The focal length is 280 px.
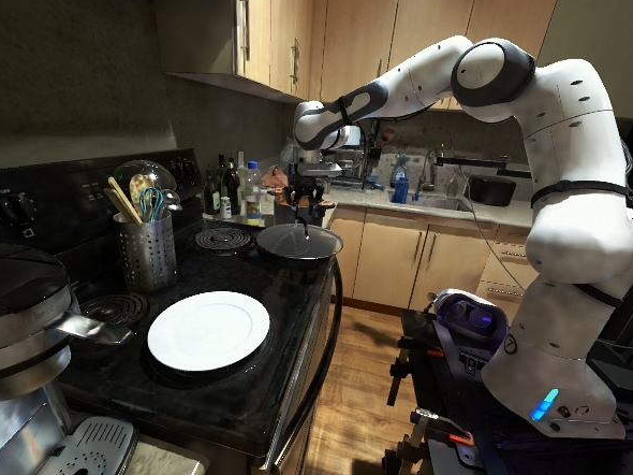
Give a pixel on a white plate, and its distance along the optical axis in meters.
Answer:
[186,324], 0.544 meters

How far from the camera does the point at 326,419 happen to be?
1.35m

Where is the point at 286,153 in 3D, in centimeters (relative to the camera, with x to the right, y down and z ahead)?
(-27.2, -73.4, 237.3)

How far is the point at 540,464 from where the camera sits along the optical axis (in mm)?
510

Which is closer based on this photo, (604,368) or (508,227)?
(604,368)

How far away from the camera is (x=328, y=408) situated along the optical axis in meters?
1.40

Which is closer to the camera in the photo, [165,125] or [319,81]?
[165,125]

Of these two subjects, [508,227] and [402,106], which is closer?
[402,106]

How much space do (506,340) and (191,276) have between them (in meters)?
0.75

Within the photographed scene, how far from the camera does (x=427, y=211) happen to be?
1705mm

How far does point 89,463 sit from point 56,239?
454mm

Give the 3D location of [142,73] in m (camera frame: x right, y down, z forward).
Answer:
(-0.579, -0.540, 0.874)

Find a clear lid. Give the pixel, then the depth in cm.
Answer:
(303, 246), 88.8 cm

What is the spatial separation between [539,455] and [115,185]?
931 mm

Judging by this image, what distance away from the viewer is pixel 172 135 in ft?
3.46

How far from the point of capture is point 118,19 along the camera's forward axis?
767 millimetres

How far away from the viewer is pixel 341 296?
2.739 ft

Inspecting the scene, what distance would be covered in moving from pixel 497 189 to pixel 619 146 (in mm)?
1651

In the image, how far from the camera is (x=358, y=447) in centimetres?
125.0
